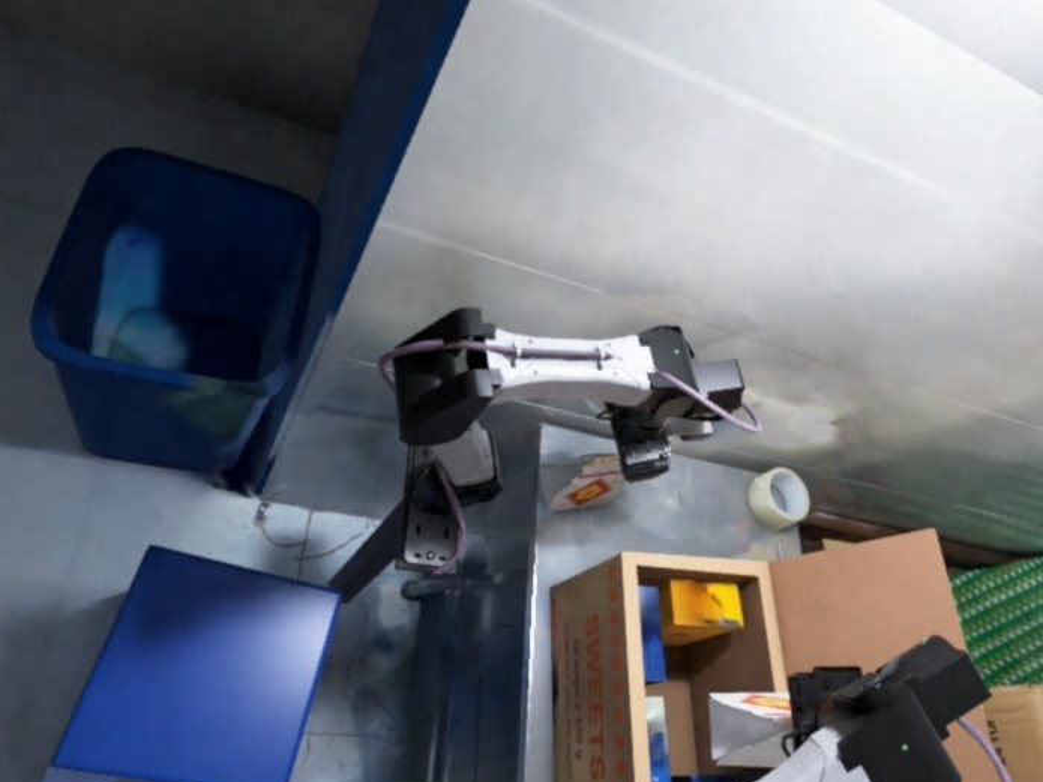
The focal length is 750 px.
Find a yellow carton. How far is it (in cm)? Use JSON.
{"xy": [707, 613], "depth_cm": 98.6}
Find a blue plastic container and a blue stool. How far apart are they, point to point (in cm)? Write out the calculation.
Blue plastic container: pixel (194, 330), depth ≈ 165.0 cm
Blue stool: pixel (221, 635), depth ≈ 100.5 cm
Difference across the image ≈ 57.0 cm
Depth difference = 165.0 - 100.5 = 64.5 cm
Straight-line distance = √(difference across the image² + depth difference²) = √(57.0² + 64.5²) = 86.1 cm
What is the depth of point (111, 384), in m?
1.17
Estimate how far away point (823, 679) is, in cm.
71.0
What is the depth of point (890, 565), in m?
0.91
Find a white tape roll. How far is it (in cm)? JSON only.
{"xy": [764, 500], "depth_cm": 129.8}
